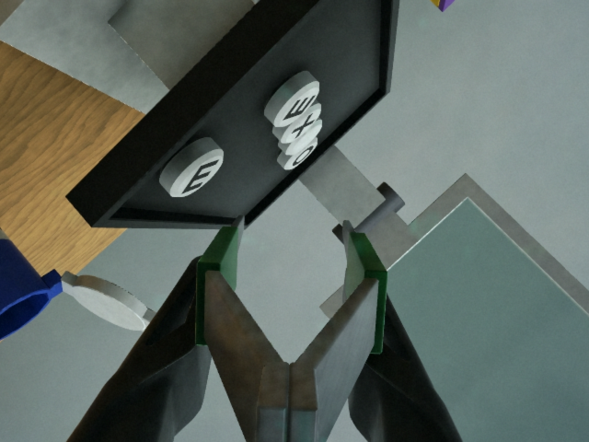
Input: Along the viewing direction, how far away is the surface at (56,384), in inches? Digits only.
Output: 24.4
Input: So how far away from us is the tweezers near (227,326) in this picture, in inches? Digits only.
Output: 2.0
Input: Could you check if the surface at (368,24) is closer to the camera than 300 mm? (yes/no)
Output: yes
